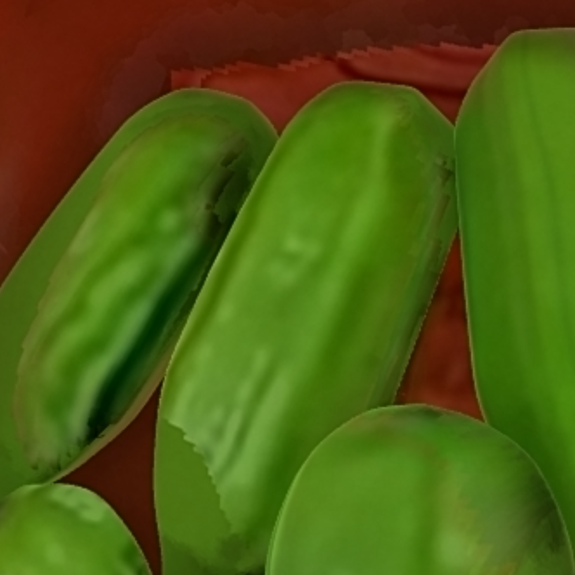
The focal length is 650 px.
The spot at (542,32) vs the spot at (113,201): is the first one nearer the camera?
Answer:
yes
How much deeper does the spot at (570,7) sit in the image than the spot at (381,189)?
Answer:
It's 2.6 centimetres deeper.
How far is the spot at (542,32) located from the spot at (570,7)?
Answer:
Close to 3.6 centimetres.
What's the as-the-crow-flies distance from the spot at (381,189) to the spot at (187,56)?
Answer:
approx 10.9 centimetres
The spot at (187,56) — depth?
Answer:
The camera is 20.1 centimetres from the spot at (187,56).
What's the range from the camera to the spot at (32,113)?
Answer:
16.2 centimetres.
